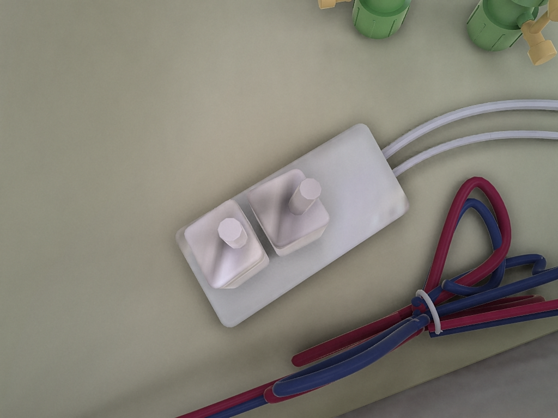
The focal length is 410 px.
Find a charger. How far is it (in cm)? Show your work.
Location: (215, 251)
Edge pixels: (197, 262), (254, 231)
Apparent size = sqrt((254 - 197)**2 + (262 - 231)**2) = 65 px
True size ~ 2.3 cm
Depth = focal length * true size / apparent size = 410 * 2.3 / 65 = 14.5 cm
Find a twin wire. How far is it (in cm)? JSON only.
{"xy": [461, 323], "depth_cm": 17.9}
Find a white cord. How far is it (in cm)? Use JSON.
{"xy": [418, 133], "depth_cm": 22.2}
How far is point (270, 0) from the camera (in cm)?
24.6
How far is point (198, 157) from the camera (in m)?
0.229
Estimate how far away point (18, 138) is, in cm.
23.4
